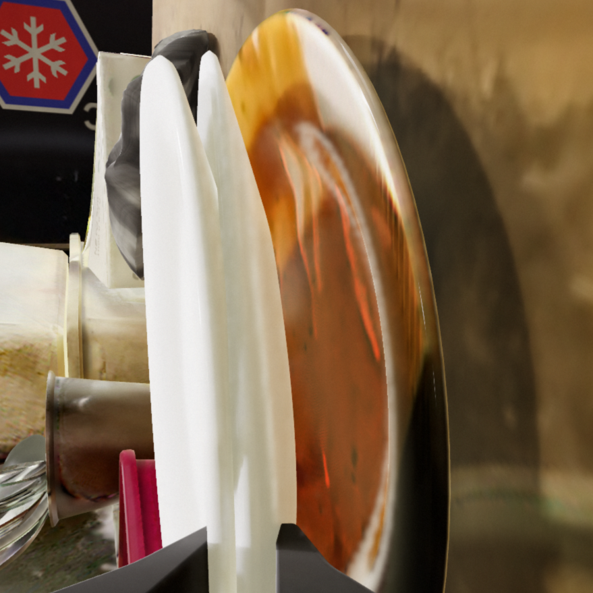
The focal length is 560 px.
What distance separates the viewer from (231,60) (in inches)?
14.26

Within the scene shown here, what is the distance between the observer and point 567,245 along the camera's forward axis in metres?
0.112

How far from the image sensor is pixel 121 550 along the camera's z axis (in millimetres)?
445

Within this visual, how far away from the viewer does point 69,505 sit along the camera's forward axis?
0.439m

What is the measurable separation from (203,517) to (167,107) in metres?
0.150

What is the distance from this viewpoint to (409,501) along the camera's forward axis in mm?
124

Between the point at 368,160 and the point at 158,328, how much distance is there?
0.553 feet

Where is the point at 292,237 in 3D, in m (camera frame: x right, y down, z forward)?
(-0.002, -0.026, 0.246)

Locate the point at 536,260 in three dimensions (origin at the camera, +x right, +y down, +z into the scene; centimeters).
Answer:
(5.1, -0.8, 12.0)

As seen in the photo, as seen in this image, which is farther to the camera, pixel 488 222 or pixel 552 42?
pixel 488 222

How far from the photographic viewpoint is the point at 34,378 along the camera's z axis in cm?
59.6

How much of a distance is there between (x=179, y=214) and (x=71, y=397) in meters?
0.282

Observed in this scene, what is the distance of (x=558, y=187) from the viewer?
0.113 meters

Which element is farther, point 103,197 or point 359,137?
point 103,197

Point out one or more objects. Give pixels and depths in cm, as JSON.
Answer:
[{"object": "white plate", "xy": [264, 431], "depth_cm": 9.9}]

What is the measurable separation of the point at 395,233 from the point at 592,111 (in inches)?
1.72

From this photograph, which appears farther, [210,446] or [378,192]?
[378,192]

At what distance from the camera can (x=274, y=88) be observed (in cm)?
20.9
